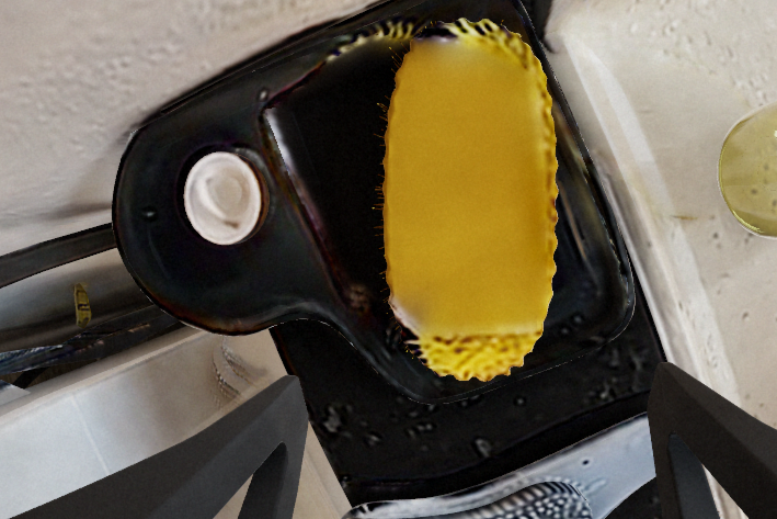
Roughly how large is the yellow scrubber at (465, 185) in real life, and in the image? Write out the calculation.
Actual size ≈ 12.2 cm
Edge pixels: (465, 18), (465, 380)
Apparent size = 380 − 18 = 362 px
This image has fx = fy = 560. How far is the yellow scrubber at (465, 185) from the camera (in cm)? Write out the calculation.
Depth = focal length × actual size / apparent size = 560 × 12.2 / 362 = 18.9 cm
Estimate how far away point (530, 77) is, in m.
0.18
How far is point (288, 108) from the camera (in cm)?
22.8
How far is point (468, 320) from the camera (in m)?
0.18
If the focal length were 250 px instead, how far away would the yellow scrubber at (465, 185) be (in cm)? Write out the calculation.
Depth = focal length × actual size / apparent size = 250 × 12.2 / 362 = 8.4 cm
